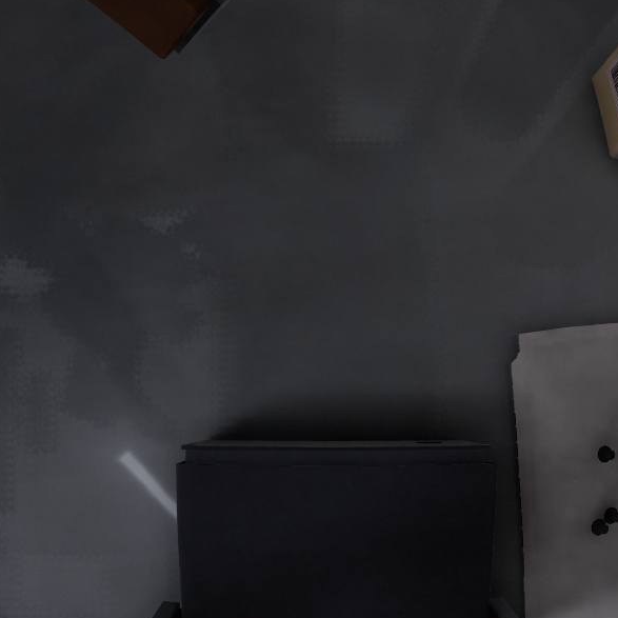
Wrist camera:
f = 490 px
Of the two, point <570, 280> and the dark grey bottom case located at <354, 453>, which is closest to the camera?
dark grey bottom case located at <354, 453>

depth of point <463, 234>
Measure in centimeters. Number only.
13.6

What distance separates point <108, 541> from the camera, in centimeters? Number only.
11.8

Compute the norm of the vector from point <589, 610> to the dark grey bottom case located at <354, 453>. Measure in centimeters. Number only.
9.5

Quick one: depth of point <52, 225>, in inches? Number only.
5.5

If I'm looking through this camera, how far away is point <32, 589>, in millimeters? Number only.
114

